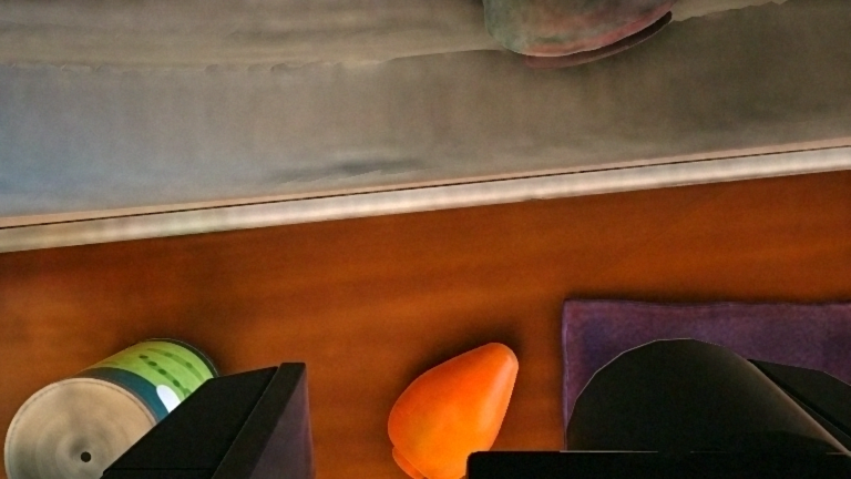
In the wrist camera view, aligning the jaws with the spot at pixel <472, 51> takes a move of 2 mm left and 53 mm up.
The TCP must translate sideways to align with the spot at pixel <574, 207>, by 40 mm right.
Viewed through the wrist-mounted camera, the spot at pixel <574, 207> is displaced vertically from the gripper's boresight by 2 mm up.
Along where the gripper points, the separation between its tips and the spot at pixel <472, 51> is 73 mm.
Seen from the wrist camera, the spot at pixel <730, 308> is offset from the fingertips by 92 mm right.
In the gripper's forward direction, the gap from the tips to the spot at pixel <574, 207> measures 151 mm.
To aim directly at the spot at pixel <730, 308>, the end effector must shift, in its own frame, down.
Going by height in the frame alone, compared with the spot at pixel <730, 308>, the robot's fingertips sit lower.
